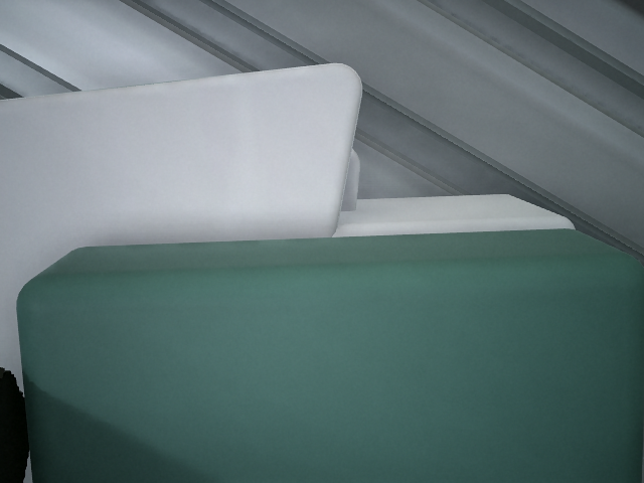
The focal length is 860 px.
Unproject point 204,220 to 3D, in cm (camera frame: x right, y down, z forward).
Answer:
(-1.8, -0.3, 13.3)

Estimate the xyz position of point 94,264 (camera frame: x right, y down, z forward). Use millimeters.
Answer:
(-30, 3, 113)

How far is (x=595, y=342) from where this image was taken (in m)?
0.107

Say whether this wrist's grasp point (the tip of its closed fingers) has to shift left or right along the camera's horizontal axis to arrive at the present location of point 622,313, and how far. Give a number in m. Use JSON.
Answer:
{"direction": "right", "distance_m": 0.030}

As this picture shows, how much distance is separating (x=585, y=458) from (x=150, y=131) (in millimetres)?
78

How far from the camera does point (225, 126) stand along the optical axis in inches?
5.15

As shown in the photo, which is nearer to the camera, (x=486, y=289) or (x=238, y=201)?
(x=486, y=289)

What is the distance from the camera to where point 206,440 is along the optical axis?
0.352 ft

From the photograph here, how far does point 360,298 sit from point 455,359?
1.4cm

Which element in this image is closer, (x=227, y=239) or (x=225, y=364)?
(x=225, y=364)

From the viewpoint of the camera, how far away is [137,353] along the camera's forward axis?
0.345ft

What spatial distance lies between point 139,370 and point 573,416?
0.180 feet

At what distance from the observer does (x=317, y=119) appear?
13.1 centimetres

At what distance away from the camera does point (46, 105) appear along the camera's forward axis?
0.130 metres

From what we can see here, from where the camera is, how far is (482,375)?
4.22 inches

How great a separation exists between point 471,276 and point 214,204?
45 millimetres

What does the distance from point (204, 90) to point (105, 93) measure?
0.015m

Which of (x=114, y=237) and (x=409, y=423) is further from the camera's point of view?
(x=114, y=237)

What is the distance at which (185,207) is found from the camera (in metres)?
0.133

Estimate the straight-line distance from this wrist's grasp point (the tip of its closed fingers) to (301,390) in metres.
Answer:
0.011

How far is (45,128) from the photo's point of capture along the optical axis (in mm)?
131

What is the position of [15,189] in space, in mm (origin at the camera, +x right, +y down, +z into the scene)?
(-47, -8, 132)

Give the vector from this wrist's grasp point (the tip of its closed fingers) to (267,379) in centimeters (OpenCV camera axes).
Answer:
(-1.4, -0.2, -0.3)

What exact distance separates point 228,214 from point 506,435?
53mm
